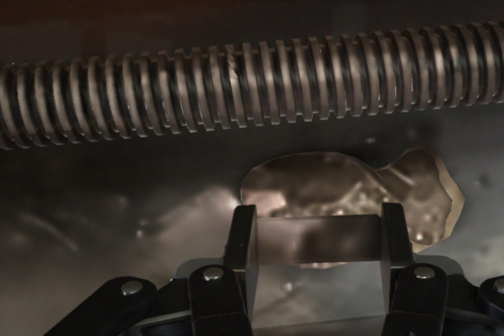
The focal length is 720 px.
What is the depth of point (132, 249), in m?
0.418
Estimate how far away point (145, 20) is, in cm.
28.7
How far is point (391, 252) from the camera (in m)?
0.185
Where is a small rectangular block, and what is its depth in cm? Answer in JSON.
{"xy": [324, 240], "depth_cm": 21.3}
